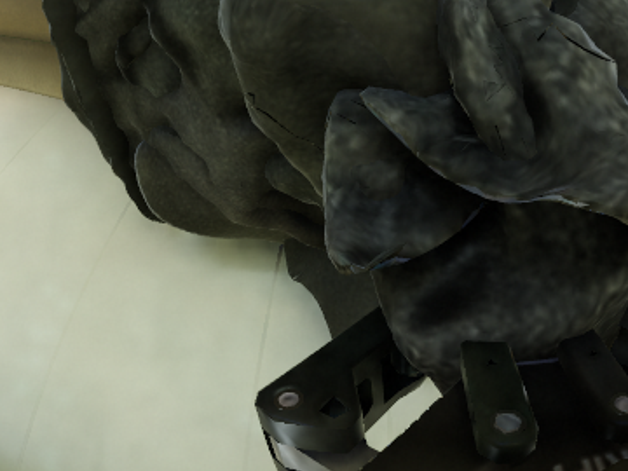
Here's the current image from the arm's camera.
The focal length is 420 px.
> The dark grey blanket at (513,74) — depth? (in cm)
8.1
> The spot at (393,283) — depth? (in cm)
11.1
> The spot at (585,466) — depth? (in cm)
5.6
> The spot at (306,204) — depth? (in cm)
23.4
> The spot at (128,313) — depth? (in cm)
24.1
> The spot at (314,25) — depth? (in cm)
9.7
